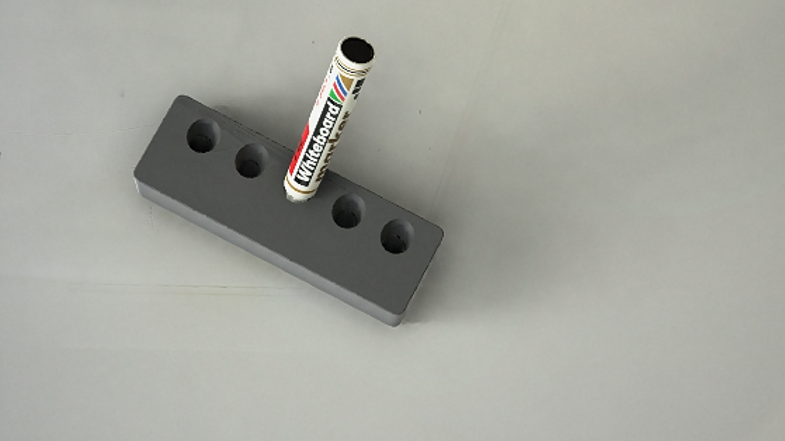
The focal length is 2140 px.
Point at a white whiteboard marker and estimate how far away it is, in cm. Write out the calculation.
Pixel: (334, 93)
Opposite edges: (312, 113), (344, 126)
Apparent size = √((344 - 312)² + (126 - 113)²) = 35 px
Physical size ≈ 1.6 cm
Depth = focal length × physical size / apparent size = 2140 × 1.6 / 35 = 97.8 cm
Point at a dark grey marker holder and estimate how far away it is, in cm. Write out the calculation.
Pixel: (202, 153)
Opposite edges: (151, 139), (422, 280)
Apparent size = √((422 - 151)² + (280 - 139)²) = 305 px
Physical size ≈ 14.6 cm
Depth = focal length × physical size / apparent size = 2140 × 14.6 / 305 = 102.4 cm
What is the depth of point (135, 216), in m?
1.048
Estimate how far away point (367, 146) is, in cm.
106.5
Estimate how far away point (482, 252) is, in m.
1.056
